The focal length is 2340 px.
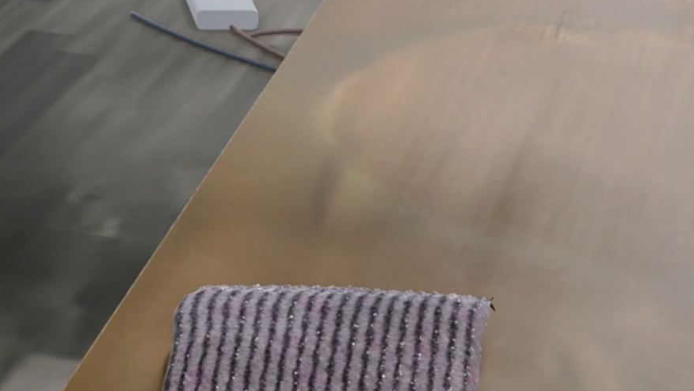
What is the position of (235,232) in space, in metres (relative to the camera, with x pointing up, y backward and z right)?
(-0.013, -0.796, -0.038)

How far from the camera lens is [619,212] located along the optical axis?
0.836 m

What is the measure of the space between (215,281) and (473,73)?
242 mm

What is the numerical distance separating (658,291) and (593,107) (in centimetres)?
17.7

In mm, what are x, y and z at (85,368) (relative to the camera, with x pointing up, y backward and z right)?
(-51, -695, -78)

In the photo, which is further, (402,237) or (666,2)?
(666,2)

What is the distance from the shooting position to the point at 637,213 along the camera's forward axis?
0.836 meters

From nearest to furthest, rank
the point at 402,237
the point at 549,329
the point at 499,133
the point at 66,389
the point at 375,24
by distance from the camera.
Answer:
1. the point at 66,389
2. the point at 549,329
3. the point at 402,237
4. the point at 499,133
5. the point at 375,24

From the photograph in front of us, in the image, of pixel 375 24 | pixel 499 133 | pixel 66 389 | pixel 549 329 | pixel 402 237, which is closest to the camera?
pixel 66 389

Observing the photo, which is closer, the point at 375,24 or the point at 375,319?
the point at 375,319

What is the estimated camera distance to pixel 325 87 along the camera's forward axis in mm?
938

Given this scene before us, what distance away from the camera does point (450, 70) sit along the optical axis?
968 mm

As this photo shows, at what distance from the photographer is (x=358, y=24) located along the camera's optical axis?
101.6cm

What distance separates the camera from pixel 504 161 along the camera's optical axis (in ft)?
2.871

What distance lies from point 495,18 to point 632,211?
220 mm

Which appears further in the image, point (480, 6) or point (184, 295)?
point (480, 6)

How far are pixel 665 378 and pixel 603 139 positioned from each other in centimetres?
20.6

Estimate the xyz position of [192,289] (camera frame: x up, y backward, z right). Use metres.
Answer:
(-0.030, -0.751, -0.049)

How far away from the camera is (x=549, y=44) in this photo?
39.73 inches

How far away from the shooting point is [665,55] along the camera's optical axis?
3.299 feet

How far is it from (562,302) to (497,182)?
10.3 centimetres

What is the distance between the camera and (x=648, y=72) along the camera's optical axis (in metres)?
0.982

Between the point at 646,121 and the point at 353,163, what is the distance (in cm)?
13.3
